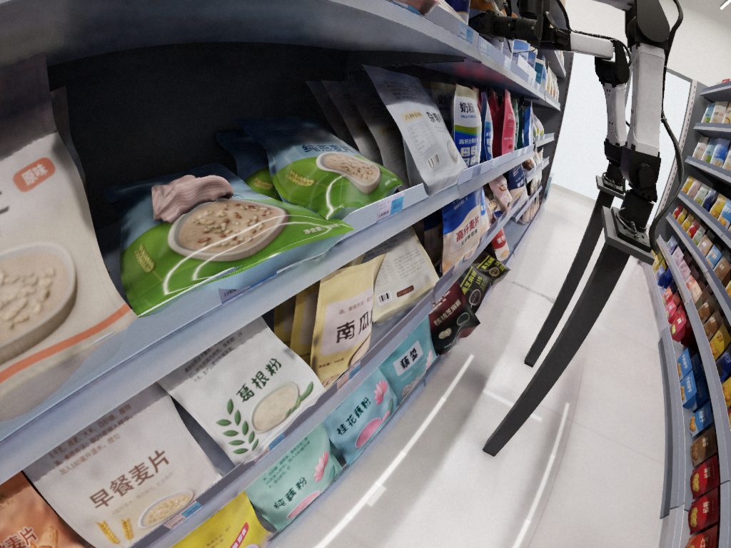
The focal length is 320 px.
The 3D distance between the green oat bag seen at <326, 187> and the yellow powder bag seen at <343, 330> comes to 9.7in.
From the viewpoint of this photo, the white grain powder bag seen at <429, 126> is 22.8in away.
The pink cloth seen at <181, 199> lies at roughly 11.6in from the camera.
The yellow powder bag seen at <343, 330> is at a depth of 20.9in.
The surface at <542, 345> sits deeper in the scene than the surface at <112, 157>, by 30.7in.
